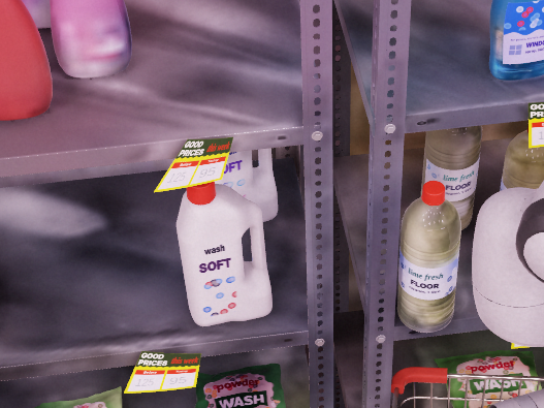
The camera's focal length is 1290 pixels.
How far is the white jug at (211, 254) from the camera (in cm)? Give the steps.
Actual size ≈ 11.8 cm
Opposite edges: (181, 259), (265, 247)
Apparent size = √((265 - 181)² + (259 - 247)²) = 85 px
Distance = focal length · actual size / apparent size = 1290 · 11.8 / 85 = 179.1 cm
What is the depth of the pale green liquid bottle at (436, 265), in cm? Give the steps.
Actual size ≈ 7.9 cm
Opposite edges: (399, 263), (458, 267)
Apparent size = √((458 - 399)² + (267 - 263)²) = 59 px
Distance = focal length · actual size / apparent size = 1290 · 7.9 / 59 = 172.7 cm
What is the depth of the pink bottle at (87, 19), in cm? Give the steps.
Actual size ≈ 9.6 cm
Opposite edges: (50, 21), (128, 17)
Apparent size = √((128 - 50)² + (21 - 17)²) = 78 px
Distance = focal length · actual size / apparent size = 1290 · 9.6 / 78 = 158.8 cm
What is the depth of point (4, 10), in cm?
149.2
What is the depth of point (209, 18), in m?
1.745
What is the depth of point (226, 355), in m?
2.302
